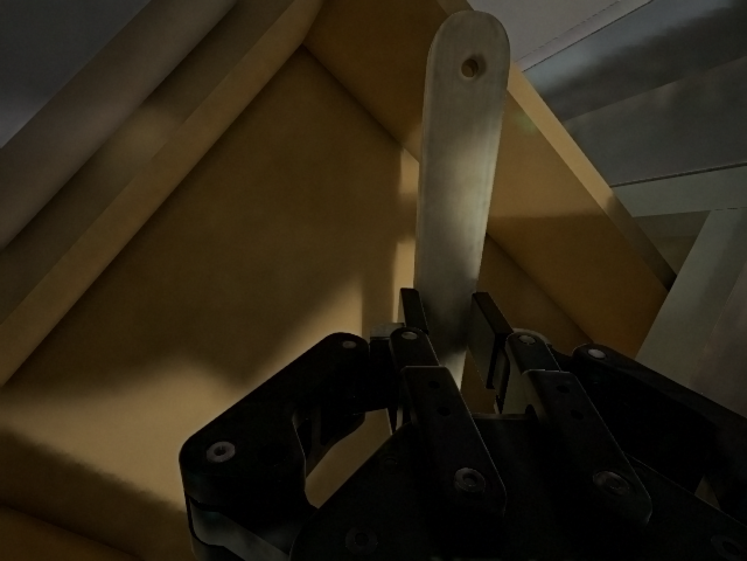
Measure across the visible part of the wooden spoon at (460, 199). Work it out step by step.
Actual span ≈ 2.7 cm
Endpoints: (417, 193), (490, 203)
Apparent span = √((490 − 417)² + (203 − 193)²) = 74 px
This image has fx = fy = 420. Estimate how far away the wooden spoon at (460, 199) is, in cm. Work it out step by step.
Distance = focal length × actual span / apparent span = 420 × 2.7 / 74 = 15.3 cm
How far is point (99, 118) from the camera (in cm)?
11.0
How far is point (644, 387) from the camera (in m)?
0.107
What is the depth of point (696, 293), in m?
0.194
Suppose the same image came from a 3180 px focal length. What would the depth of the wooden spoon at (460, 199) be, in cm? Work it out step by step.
Distance = focal length × actual span / apparent span = 3180 × 2.7 / 74 = 116.0 cm
